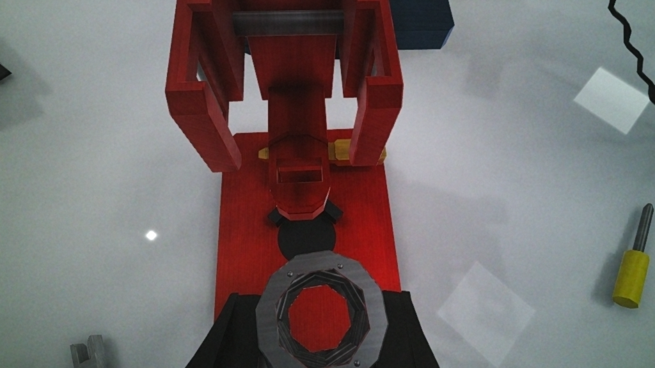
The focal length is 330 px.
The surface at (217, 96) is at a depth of 82 millimetres.
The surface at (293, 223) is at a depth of 231 millimetres.
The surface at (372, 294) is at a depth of 70 millimetres.
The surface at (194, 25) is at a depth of 66 millimetres.
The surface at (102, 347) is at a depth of 206 millimetres.
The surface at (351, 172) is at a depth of 246 millimetres.
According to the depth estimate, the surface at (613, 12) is 220 millimetres from the camera.
